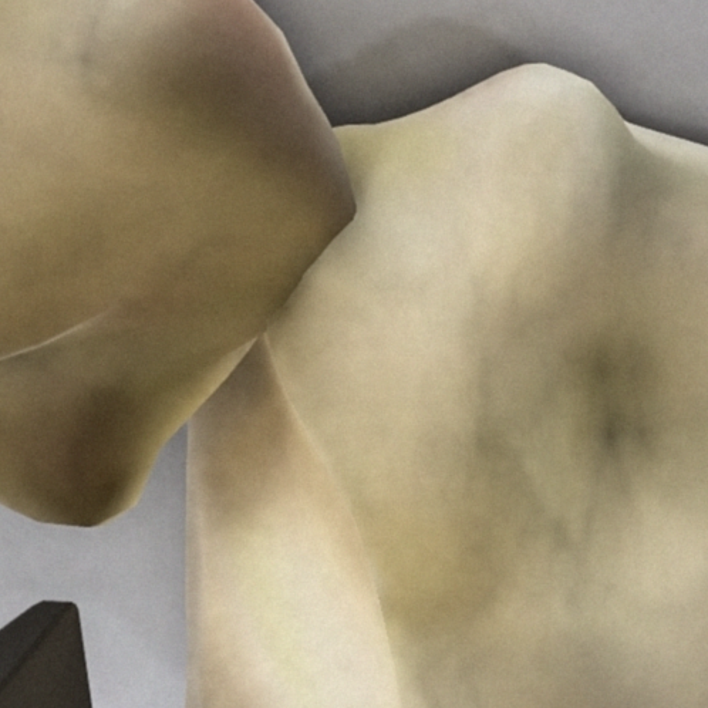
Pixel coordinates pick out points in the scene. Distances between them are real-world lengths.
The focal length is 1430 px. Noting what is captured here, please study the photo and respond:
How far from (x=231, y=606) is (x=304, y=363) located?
2.8cm

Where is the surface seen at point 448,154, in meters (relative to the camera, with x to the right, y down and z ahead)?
(0.006, -0.013, 0.090)

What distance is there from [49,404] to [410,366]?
0.077 ft

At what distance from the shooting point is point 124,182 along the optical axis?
7.7 cm

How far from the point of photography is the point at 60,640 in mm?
111

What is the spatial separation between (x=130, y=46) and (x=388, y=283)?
21mm

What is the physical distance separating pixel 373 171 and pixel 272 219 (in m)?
0.01

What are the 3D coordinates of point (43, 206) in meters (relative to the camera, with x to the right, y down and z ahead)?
(-0.015, -0.007, 0.072)

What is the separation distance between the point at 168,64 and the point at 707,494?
43mm

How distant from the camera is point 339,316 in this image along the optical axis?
3.26 inches

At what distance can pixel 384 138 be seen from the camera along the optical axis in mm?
95

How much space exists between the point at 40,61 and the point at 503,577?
40 millimetres

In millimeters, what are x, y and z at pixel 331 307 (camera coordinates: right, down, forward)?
(-1, -3, 83)

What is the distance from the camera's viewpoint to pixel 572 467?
0.290 ft

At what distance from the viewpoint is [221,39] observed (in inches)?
3.39

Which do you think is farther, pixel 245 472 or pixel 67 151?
pixel 245 472

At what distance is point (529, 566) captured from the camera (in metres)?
0.09

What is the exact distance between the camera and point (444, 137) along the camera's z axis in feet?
0.30

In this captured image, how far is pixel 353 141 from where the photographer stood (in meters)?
0.10

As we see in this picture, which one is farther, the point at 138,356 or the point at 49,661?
the point at 49,661
